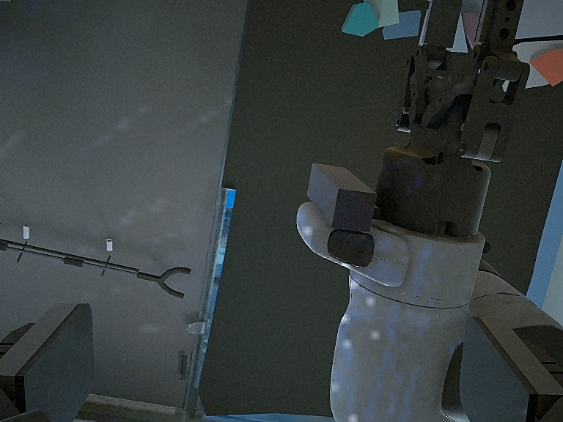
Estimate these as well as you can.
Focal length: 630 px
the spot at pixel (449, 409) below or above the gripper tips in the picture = Below.
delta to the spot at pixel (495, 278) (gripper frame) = Right 0.178 m, down 0.110 m and forward 0.364 m.
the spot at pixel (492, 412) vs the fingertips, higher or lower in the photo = Lower.
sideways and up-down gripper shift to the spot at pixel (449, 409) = Right 0.116 m and down 0.170 m.
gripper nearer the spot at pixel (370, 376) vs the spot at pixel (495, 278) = The spot at pixel (370, 376).
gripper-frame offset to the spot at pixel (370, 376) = Right 0.061 m, down 0.146 m and forward 0.260 m.
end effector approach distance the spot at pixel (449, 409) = 0.258 m.
